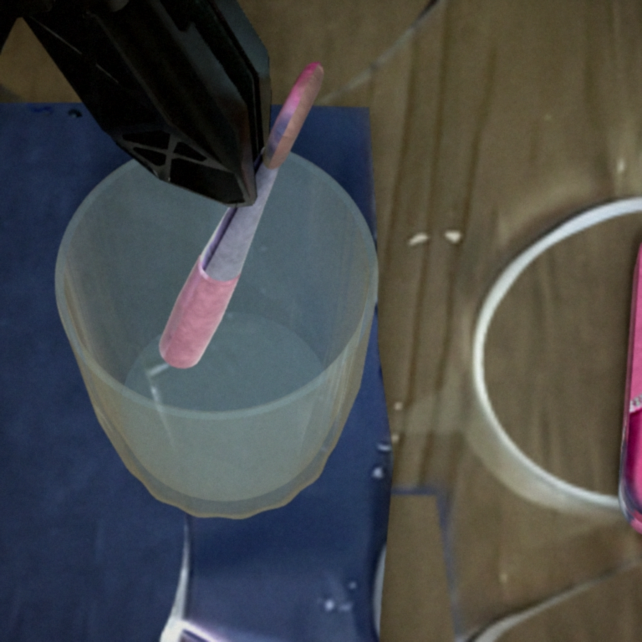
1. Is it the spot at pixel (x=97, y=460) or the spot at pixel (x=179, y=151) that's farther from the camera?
spot at pixel (x=97, y=460)
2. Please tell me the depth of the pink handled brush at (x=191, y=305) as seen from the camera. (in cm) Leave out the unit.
54.2
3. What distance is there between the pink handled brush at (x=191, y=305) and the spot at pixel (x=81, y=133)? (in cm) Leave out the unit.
11.6
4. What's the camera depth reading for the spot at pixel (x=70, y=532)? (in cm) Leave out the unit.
58.8
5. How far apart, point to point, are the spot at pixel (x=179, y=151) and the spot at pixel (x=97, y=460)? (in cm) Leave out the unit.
13.9
